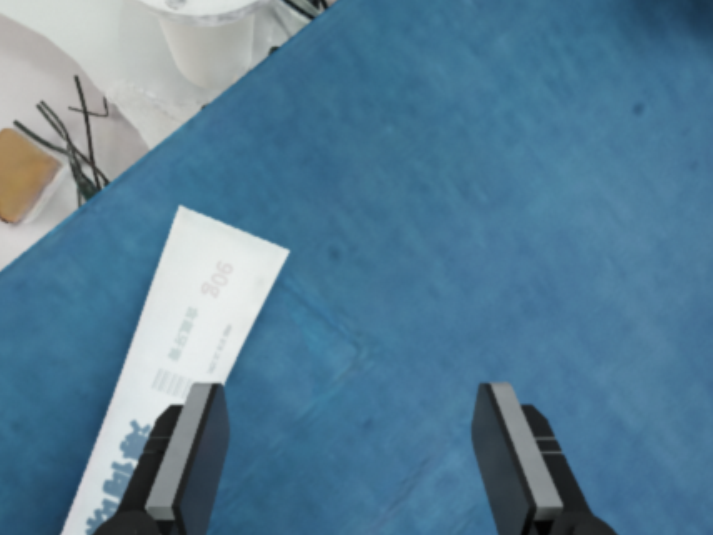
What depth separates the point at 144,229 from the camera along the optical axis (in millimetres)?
223

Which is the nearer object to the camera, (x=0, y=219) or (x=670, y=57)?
(x=670, y=57)

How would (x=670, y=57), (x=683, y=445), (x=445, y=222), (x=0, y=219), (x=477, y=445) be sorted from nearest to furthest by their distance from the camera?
1. (x=477, y=445)
2. (x=445, y=222)
3. (x=670, y=57)
4. (x=683, y=445)
5. (x=0, y=219)

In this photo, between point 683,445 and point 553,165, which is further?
point 683,445

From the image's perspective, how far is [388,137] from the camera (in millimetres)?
245

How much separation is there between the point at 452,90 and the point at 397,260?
0.286 ft

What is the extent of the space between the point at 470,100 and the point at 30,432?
0.256 meters

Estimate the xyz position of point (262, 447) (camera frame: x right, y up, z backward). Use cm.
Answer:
(-4.6, -8.8, -24.3)

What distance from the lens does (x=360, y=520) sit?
25.7 cm

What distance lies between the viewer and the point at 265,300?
0.238 m

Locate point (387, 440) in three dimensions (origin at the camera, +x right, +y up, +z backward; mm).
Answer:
(16, -89, -257)

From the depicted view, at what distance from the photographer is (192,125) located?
22.5 centimetres

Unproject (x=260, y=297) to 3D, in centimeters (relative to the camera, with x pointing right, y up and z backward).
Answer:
(-4.4, -1.4, -23.2)

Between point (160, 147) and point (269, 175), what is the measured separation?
0.049 metres

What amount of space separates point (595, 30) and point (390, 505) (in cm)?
26.6

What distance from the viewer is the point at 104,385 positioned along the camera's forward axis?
0.224 m

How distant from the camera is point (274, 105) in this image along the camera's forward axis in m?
0.232

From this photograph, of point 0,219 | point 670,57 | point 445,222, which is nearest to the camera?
point 445,222

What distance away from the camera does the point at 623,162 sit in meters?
0.275

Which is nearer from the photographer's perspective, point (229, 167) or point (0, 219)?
point (229, 167)

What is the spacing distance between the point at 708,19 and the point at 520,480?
0.295 metres

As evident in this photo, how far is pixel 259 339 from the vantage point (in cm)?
23.8

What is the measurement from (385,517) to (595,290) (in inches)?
6.47
